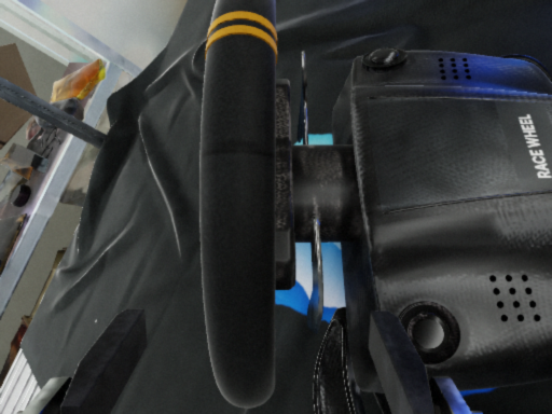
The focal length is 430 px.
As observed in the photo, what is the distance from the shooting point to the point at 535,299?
23.7 centimetres

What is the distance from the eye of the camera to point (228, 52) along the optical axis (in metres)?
0.183

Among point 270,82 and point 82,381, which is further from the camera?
point 270,82

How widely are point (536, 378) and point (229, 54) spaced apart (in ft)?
0.811

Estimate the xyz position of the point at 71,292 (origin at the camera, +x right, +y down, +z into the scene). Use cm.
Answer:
(-36.9, 15.5, 77.2)

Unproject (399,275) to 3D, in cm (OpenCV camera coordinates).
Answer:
(7.1, 3.9, 24.6)

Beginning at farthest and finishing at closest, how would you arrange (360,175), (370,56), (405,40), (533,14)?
(405,40) → (533,14) → (370,56) → (360,175)

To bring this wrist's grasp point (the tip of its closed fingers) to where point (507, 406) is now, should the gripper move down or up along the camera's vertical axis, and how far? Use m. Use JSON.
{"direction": "down", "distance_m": 0.094}

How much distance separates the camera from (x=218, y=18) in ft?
0.645

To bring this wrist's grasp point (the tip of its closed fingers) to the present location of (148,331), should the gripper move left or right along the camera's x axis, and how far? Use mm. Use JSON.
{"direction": "left", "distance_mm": 172}

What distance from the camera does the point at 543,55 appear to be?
14.77 inches

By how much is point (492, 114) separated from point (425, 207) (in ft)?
0.258

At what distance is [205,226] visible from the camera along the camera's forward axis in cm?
17.5

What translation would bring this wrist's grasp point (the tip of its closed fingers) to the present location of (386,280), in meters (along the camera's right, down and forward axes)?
(0.071, -0.004, 0.082)

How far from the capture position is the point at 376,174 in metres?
0.250

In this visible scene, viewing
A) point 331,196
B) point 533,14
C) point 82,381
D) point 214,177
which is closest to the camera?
point 82,381

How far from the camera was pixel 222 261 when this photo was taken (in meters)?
0.173

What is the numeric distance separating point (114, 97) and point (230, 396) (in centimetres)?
76.7

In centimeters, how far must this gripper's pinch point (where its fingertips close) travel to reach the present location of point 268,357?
4.3

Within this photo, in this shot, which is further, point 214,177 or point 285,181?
point 285,181

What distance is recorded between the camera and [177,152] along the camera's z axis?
722 millimetres

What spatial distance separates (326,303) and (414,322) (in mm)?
198

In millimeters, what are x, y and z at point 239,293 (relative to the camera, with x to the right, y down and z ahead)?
(-15, 36, 177)

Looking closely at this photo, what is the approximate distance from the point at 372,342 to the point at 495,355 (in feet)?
0.384

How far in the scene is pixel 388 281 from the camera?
0.247 m

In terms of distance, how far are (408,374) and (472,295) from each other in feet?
0.444
